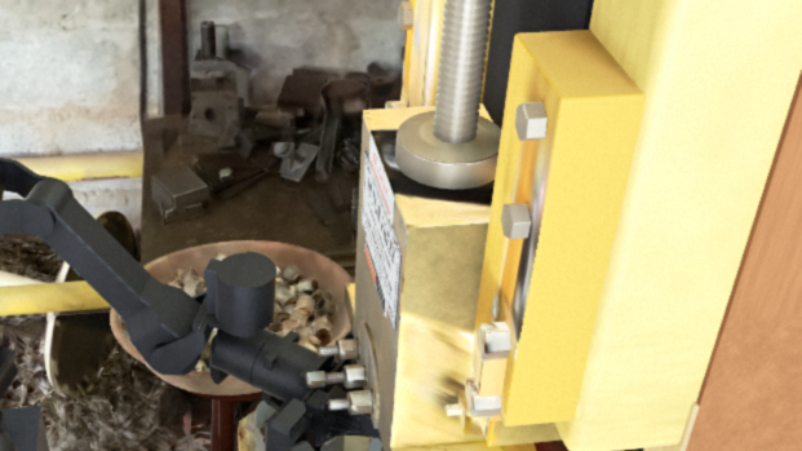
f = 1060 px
Before the grasp: does the steel block at <181, 189> fit within a 20 centimetres grip aperture? (Y/N)
Y
the depth at the steel block at <181, 189>, in cm? Just the number.
196
